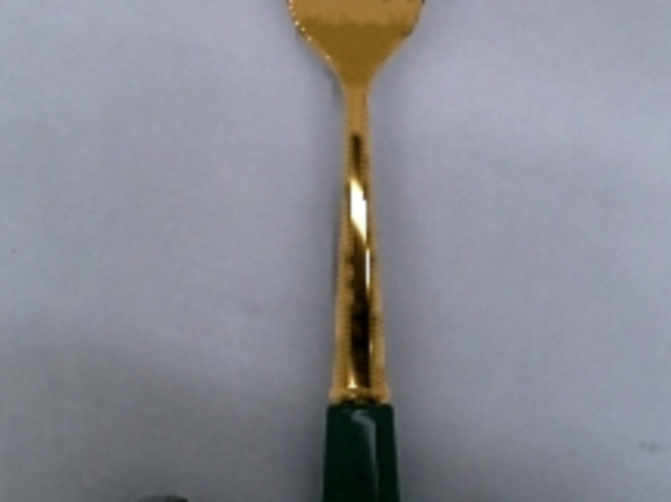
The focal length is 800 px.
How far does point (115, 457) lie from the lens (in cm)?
12.5

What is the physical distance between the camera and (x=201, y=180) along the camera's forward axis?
12.9cm

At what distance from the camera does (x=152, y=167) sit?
0.424 ft

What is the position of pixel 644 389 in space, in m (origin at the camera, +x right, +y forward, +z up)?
(0.050, 0.123, -0.024)

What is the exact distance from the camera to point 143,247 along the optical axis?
128mm

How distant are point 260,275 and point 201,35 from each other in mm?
42

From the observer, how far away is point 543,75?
5.06 inches

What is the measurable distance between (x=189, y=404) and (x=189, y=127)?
4.5 centimetres

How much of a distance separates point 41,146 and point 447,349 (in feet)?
0.247

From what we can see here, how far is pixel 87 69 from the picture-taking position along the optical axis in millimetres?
131

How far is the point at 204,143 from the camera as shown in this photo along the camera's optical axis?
129mm

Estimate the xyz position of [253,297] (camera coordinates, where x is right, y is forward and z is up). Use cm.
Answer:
(-1.3, 12.7, -0.7)

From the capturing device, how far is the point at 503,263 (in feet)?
0.412
